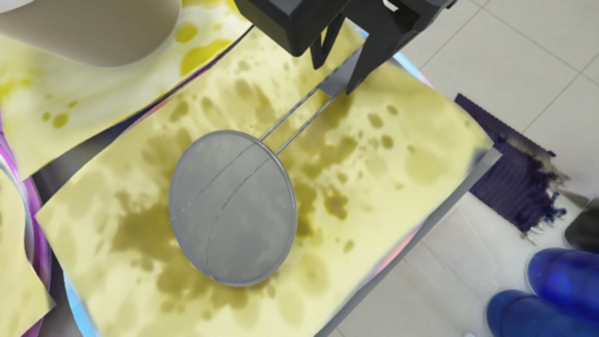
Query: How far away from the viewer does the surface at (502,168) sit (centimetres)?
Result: 97.9 cm.
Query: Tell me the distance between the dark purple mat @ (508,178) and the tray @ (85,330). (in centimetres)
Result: 148.3 cm.
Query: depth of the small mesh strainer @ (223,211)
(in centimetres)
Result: 17.5 cm.
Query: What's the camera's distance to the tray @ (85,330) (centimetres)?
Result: 22.4 cm.
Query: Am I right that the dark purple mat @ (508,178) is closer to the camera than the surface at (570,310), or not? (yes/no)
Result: No.
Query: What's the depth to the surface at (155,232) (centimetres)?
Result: 24.5 cm.
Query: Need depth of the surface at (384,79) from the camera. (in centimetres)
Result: 23.1 cm.
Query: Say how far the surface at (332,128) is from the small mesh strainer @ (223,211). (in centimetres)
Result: 15.7 cm.
